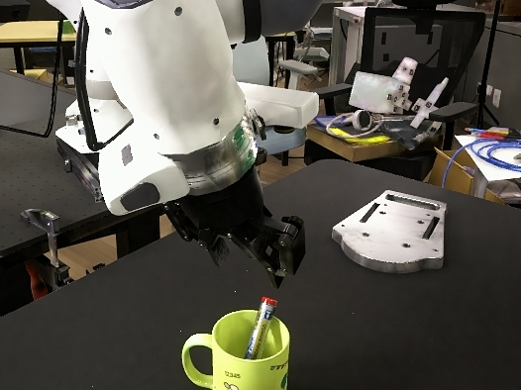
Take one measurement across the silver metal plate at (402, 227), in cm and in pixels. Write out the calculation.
True size ≈ 18.9 cm
Edges: (333, 226), (444, 236)
Apparent size = √((444 − 333)² + (236 − 226)²) = 111 px
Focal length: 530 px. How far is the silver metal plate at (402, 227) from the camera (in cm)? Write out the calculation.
Distance from the camera = focal length × true size / apparent size = 530 × 18.9 / 111 = 90.2 cm
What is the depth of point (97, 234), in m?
1.023
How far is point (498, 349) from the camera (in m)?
0.697
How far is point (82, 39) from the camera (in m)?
0.401
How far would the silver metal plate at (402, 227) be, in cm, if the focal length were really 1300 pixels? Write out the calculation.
Distance from the camera = focal length × true size / apparent size = 1300 × 18.9 / 111 = 221.4 cm
